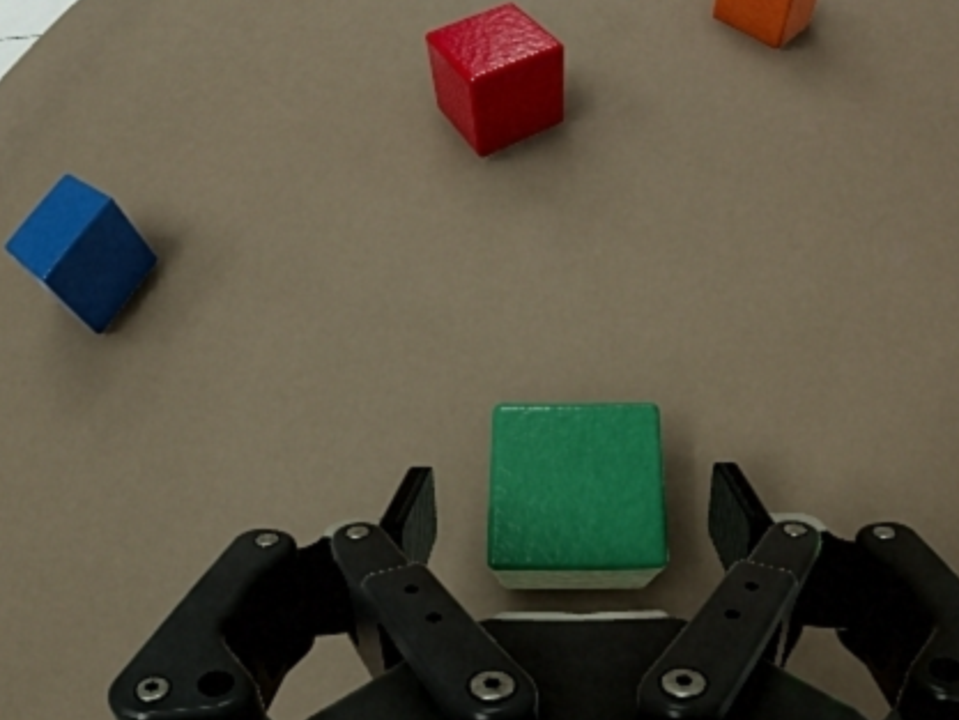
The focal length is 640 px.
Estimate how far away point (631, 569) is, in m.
0.162
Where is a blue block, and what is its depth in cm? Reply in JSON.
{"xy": [93, 274], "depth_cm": 23.5}
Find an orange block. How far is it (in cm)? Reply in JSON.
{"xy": [773, 12], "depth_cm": 33.1}
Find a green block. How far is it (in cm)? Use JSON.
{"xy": [601, 523], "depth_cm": 16.7}
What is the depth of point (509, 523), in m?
0.167
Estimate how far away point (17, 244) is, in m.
0.219
